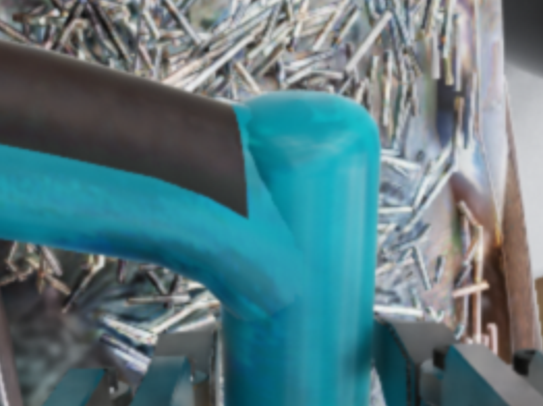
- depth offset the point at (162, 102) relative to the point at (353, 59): -4 inches.
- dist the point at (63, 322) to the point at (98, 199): 5 inches.
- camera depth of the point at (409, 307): 14 inches.
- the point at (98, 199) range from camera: 7 inches.
